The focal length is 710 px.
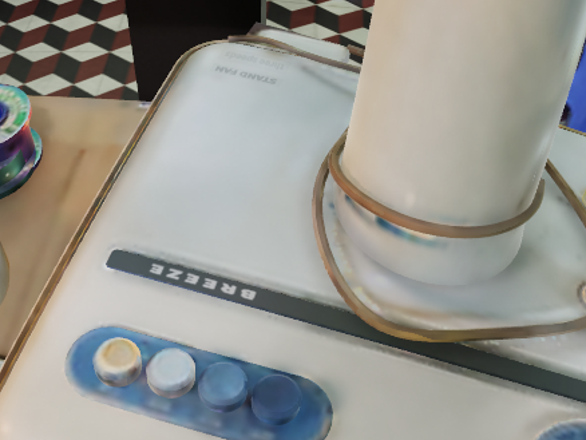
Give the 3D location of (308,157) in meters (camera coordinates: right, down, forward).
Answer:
(0.007, -0.028, 0.322)

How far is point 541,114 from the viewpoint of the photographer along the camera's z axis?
0.754 ft

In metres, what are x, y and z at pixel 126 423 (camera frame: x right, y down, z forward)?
(-0.056, 0.068, 0.227)

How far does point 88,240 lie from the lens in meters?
0.279

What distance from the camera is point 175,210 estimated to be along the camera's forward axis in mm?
293

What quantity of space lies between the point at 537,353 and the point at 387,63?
125 millimetres

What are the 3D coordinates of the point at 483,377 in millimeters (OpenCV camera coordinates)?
(72, 57, 255)

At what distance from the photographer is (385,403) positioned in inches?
9.60

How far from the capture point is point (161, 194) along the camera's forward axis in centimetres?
29.8

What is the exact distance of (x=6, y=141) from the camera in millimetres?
334

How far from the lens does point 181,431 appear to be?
228 millimetres

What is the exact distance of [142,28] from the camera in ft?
1.950

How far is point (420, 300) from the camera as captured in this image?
0.276 metres
